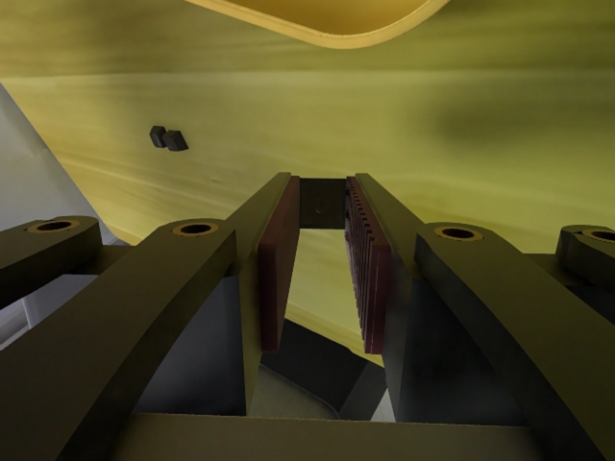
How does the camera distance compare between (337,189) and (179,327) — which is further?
(337,189)

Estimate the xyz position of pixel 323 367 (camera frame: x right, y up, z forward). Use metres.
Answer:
(0.022, -0.189, 0.504)

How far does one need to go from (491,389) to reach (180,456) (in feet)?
0.142

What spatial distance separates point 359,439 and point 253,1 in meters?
0.144

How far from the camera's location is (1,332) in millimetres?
617

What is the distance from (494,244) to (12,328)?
803mm

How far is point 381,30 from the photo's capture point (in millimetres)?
104

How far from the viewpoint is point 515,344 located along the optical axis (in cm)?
2.6

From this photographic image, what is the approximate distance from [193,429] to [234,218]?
1.99 inches

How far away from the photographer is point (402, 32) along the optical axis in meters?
0.101

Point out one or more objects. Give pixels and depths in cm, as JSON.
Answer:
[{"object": "black key cap", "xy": [175, 143], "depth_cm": 31.9}]

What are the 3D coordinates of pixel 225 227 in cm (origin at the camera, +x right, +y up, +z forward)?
(-1.1, 0.0, 5.0)

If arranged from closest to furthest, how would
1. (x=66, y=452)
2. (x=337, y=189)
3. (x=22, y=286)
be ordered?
(x=66, y=452) < (x=22, y=286) < (x=337, y=189)

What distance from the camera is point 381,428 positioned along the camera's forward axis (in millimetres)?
24

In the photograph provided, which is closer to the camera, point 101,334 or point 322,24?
point 101,334

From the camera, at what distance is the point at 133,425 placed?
0.079 feet

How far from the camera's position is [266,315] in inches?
2.52

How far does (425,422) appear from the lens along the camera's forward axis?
0.169ft
